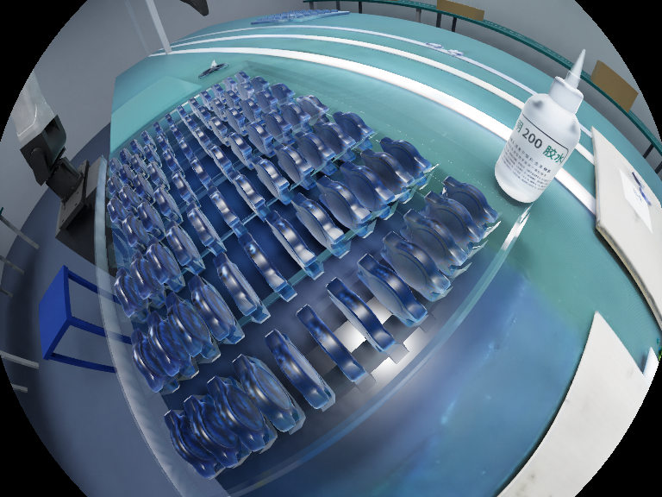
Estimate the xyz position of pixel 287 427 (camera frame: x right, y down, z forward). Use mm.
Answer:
(-20, 83, 89)

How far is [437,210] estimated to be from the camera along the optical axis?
13.9 cm

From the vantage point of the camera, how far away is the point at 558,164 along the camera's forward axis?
11.7 centimetres

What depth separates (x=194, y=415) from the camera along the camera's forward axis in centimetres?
8.9

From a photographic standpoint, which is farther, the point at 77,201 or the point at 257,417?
the point at 77,201

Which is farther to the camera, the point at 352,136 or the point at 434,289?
the point at 352,136

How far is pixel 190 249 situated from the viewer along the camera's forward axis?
0.153 m

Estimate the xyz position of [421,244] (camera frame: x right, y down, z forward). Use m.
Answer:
(0.056, -0.002, 0.139)

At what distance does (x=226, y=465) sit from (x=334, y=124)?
0.773ft

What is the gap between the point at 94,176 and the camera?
273 millimetres

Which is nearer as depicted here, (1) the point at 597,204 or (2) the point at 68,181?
(1) the point at 597,204

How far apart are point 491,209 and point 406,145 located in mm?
74

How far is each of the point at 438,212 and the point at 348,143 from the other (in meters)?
0.084

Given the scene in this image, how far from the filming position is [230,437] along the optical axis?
3.75 inches

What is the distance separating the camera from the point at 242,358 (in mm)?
106

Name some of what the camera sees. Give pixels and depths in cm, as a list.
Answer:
- glossy blue disc (234,404): 9.6 cm

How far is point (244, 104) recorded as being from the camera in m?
0.222

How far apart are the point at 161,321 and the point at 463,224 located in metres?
0.198
